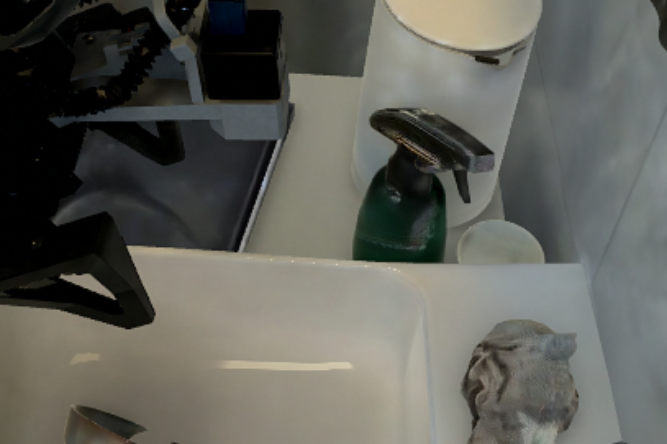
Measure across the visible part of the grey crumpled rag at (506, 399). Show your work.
True span ≈ 7.3 cm
Opposite edges: (465, 399), (578, 399)
Span in the image = 578 − 465 = 113 px
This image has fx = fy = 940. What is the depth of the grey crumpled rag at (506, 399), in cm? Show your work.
Distance from the camera = focal length × true span ÷ span in the image = 940 × 7.3 ÷ 113 = 60.7 cm
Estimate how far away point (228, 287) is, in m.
0.684
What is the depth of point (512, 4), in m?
0.744
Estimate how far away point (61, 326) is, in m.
0.684
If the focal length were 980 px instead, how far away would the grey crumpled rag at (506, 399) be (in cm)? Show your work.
Distance from the camera = focal length × true span ÷ span in the image = 980 × 7.3 ÷ 113 = 63.3 cm
